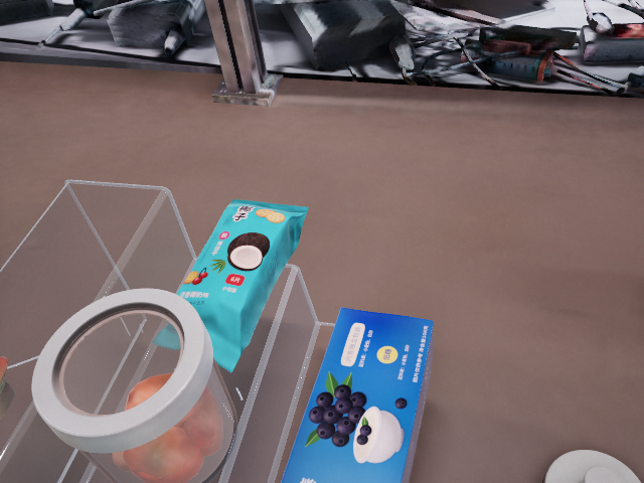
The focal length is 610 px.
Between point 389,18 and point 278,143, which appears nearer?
point 278,143

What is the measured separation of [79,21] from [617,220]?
31.84 inches

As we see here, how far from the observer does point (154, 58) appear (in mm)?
830

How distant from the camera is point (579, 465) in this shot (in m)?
0.383

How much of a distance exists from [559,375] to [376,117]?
361mm

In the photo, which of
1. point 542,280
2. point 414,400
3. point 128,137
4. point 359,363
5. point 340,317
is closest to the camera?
point 414,400

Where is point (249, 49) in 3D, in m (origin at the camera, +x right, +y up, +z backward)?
(-0.083, 0.219, -0.693)

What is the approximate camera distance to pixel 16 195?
26.02 inches

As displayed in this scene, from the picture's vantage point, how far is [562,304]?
18.90 inches

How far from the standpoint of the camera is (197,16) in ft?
2.915

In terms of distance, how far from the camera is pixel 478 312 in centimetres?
48.4

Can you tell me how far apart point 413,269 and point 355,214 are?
8.8 cm

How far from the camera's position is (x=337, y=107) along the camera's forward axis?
707mm

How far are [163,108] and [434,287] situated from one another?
431 mm

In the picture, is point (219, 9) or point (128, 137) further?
point (128, 137)

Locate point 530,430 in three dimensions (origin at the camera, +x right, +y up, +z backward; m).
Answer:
(0.141, -0.128, -0.411)

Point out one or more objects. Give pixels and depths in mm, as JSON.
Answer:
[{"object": "clear jar", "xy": [201, 440], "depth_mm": 287}, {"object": "blue box", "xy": [371, 365], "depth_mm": 361}]

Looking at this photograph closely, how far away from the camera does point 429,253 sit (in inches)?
21.03
